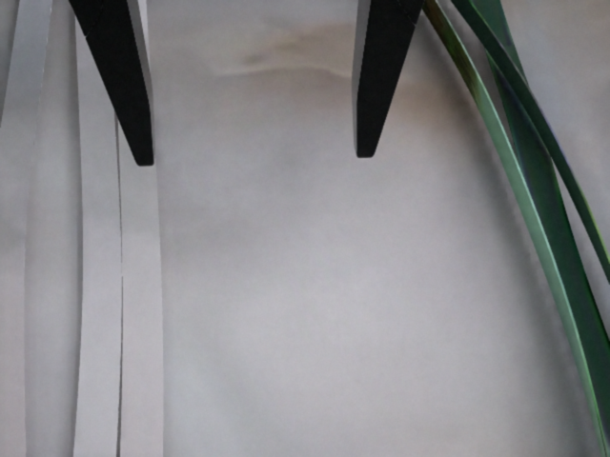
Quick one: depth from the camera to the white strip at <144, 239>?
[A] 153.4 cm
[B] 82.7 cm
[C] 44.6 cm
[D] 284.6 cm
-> [C]
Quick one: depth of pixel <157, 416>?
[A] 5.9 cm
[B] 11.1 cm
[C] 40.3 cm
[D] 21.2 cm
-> [C]
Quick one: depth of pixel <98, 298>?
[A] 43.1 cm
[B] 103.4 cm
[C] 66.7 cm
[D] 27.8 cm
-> [A]
